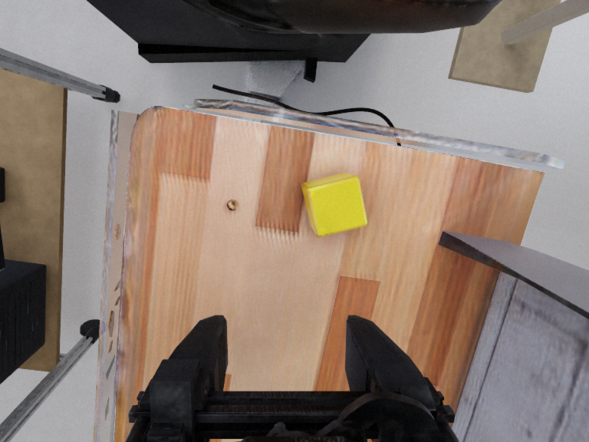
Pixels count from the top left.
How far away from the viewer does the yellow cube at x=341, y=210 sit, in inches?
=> About 7.4 in from the camera.
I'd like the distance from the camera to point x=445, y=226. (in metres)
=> Approximately 0.227 m.
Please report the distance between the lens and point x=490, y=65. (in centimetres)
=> The camera is 72.1 cm from point x=490, y=65.
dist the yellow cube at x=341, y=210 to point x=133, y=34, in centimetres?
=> Best guess: 56.4 cm.
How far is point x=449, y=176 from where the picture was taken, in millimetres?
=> Somewhere near 220 mm.
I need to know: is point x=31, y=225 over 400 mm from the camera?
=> Yes
